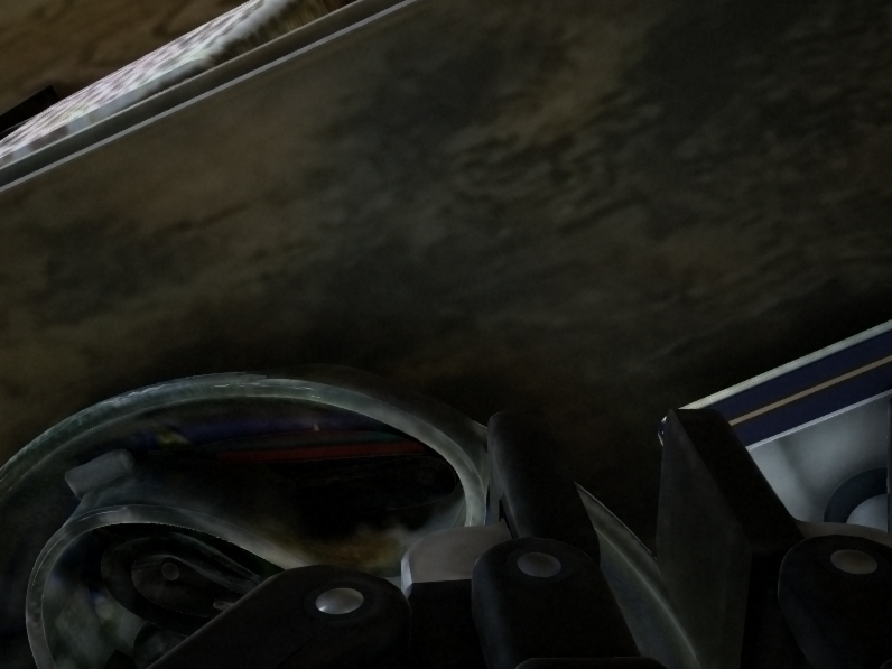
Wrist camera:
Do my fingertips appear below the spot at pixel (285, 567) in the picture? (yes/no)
No.
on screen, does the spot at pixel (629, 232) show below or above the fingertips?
The spot at pixel (629, 232) appears above the fingertips in the camera image.
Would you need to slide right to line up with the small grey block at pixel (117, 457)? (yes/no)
No
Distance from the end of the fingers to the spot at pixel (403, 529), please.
My estimate: 25.8 centimeters.
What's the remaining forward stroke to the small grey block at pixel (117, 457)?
Around 23.8 centimeters to go.
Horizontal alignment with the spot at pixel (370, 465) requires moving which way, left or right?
left
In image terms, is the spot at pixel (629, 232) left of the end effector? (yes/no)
No
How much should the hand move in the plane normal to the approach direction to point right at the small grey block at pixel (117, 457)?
The gripper should go 10.3 centimeters left and 10.2 centimeters down.
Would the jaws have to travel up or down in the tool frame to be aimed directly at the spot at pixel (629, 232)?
To aim directly at the spot at pixel (629, 232), the end effector must shift, in its own frame, down.
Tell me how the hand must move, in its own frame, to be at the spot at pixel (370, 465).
The hand-frame displacement from the fingertips to the spot at pixel (370, 465) is 2.4 centimeters left, 10.4 centimeters down and 23.4 centimeters forward.
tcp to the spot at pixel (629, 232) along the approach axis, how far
Roughly 22.7 centimeters.
